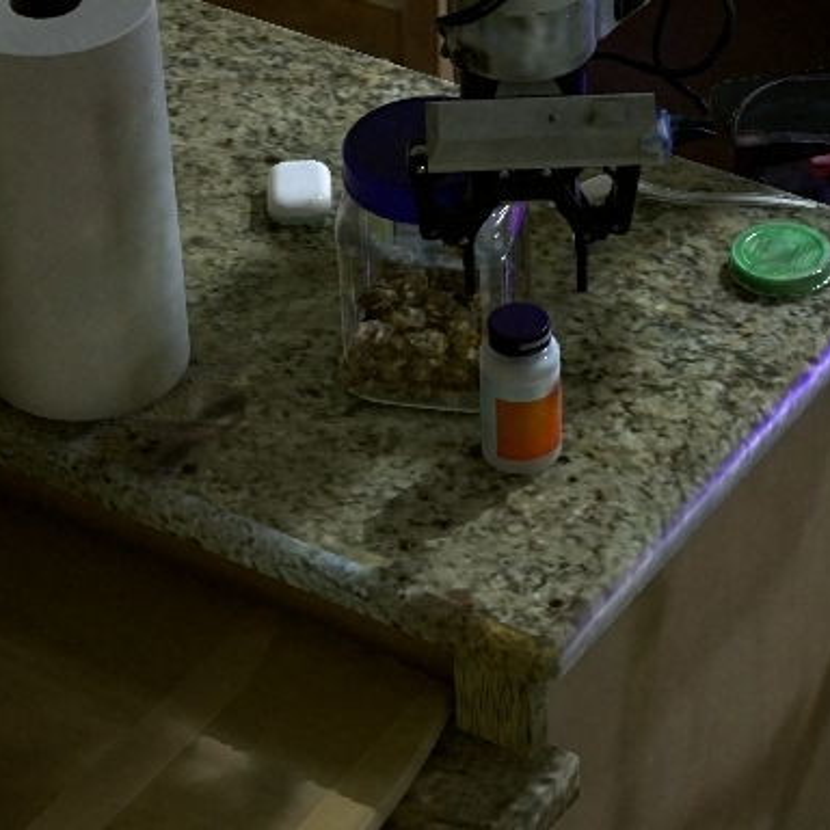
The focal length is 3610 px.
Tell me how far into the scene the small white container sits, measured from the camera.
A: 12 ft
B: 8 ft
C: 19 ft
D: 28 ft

B: 8 ft

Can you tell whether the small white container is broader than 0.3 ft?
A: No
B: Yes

A: No

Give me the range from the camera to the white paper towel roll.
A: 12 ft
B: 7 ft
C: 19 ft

B: 7 ft

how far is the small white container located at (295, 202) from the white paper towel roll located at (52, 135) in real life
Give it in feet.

1 ft

